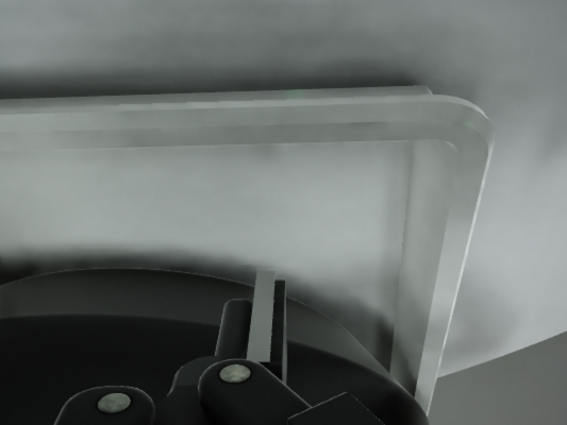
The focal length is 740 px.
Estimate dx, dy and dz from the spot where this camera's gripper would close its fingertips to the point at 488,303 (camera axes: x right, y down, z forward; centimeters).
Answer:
(4.7, 1.8, 13.4)

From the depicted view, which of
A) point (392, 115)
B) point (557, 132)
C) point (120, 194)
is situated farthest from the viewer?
point (120, 194)

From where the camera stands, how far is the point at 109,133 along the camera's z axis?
0.179 m

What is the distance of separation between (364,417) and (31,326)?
16.7 centimetres

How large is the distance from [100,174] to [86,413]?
0.430ft

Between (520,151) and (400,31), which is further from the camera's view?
(520,151)

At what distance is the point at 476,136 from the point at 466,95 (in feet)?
0.100

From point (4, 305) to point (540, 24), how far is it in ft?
0.636

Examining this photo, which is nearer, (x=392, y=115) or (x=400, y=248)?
(x=392, y=115)

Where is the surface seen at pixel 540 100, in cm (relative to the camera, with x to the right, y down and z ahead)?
(7.0, -3.1, 20.3)

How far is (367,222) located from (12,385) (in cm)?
12.4

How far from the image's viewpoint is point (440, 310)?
254 mm

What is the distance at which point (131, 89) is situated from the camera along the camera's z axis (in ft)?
0.673

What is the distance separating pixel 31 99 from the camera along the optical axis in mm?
204

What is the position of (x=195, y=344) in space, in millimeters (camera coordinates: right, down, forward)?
(-28, 42, 237)

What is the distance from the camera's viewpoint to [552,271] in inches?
11.11

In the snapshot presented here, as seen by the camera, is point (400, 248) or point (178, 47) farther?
point (400, 248)

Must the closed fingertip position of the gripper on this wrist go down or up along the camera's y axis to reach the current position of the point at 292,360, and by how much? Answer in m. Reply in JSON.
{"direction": "down", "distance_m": 0.030}

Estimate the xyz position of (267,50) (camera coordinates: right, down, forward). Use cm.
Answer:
(-0.4, -4.2, 19.1)

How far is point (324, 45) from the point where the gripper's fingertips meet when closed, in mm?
70

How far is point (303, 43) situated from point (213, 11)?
0.080ft

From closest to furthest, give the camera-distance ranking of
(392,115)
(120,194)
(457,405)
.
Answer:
(392,115)
(120,194)
(457,405)

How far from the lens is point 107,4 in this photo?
7.08 inches

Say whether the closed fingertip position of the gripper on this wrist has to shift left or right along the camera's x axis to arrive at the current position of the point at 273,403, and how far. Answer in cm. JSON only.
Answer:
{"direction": "left", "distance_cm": 4.0}

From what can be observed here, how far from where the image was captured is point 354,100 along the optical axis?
175 millimetres

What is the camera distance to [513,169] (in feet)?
0.753

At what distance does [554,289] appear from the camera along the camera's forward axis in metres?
0.294
